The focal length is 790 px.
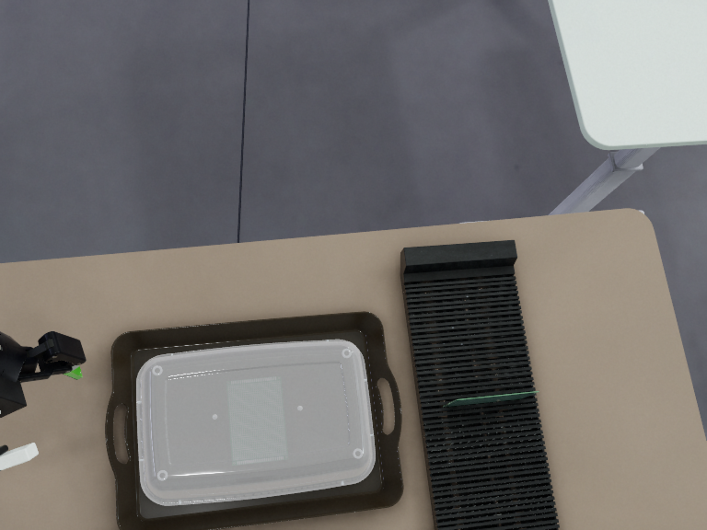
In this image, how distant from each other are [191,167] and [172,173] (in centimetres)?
5.6

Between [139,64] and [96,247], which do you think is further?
[139,64]

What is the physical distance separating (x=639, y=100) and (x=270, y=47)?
1248 millimetres

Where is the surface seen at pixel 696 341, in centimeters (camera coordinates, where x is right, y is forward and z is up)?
(96.8, 223.8, -21.7)

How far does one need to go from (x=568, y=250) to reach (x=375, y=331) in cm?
35.4

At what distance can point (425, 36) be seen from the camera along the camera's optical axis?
7.902 ft

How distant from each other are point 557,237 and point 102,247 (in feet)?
4.19

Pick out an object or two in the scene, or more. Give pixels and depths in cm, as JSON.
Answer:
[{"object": "black pcb rack", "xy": [454, 261], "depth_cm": 120.4}, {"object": "green pcb", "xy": [453, 403], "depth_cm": 113.0}, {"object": "dark serving tray", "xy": [326, 502], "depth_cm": 111.8}, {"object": "white translucent box", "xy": [234, 397], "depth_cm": 104.7}]

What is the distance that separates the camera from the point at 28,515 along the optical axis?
3.517 feet

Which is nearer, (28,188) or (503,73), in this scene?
(28,188)

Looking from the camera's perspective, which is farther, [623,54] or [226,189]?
[226,189]

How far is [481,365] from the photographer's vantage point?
1188 mm

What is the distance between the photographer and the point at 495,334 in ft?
3.95

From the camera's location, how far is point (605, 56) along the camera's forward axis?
4.622 ft

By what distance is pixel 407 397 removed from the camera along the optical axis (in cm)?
118.5

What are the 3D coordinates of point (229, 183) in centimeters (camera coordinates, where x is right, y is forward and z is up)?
(-34.2, 219.1, 22.5)

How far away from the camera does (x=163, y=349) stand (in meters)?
1.16

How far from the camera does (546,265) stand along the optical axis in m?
1.28
